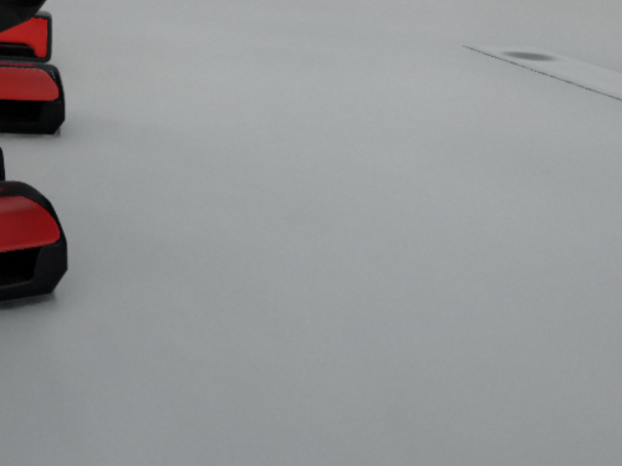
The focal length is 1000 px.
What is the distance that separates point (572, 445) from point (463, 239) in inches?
5.90

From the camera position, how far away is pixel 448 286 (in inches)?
13.80

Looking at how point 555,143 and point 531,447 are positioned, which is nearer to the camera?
point 531,447

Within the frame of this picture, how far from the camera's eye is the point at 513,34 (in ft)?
3.229

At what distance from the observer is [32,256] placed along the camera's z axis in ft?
0.959

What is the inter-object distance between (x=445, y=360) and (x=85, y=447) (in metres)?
0.114

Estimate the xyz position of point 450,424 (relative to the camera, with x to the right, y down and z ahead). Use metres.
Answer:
(0.036, 0.049, 0.261)

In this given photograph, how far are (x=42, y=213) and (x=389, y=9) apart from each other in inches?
32.78

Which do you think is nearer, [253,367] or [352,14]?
[253,367]

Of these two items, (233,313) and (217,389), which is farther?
(233,313)

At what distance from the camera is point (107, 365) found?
0.266 m

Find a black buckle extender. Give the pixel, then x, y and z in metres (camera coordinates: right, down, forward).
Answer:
[20, 240], at (-0.085, 0.002, 0.287)

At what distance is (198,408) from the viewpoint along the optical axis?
251 mm

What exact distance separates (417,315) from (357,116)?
0.904ft

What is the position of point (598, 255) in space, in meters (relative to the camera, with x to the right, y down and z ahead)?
(0.111, 0.009, 0.400)

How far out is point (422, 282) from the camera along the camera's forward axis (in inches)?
13.81

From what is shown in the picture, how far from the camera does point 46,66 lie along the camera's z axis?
475 mm

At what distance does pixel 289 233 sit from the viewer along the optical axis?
1.255ft
